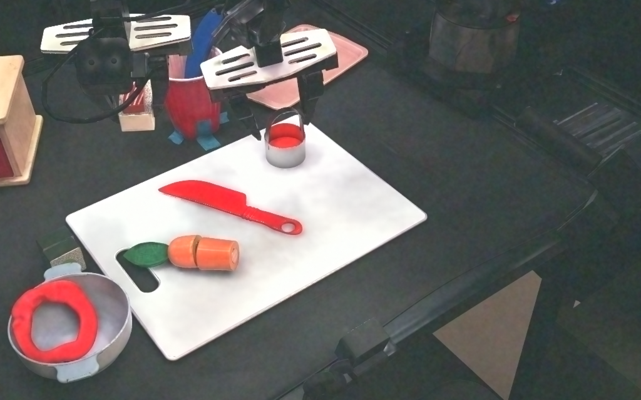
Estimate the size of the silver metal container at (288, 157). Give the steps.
Real span ≈ 8.2 cm
Edges: (284, 107), (284, 168)
Span in the image = 168 - 107 = 61 px
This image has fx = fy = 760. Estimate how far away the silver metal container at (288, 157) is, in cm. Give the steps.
Distance = focal length · real span / span in the image = 760 · 8.2 / 61 = 102.2 cm
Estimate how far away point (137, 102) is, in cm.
83.6
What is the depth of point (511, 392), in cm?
157.1
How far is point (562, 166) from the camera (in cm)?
101.3
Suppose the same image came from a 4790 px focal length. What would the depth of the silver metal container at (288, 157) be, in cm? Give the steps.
Distance = focal length · real span / span in the image = 4790 · 8.2 / 61 = 643.9 cm
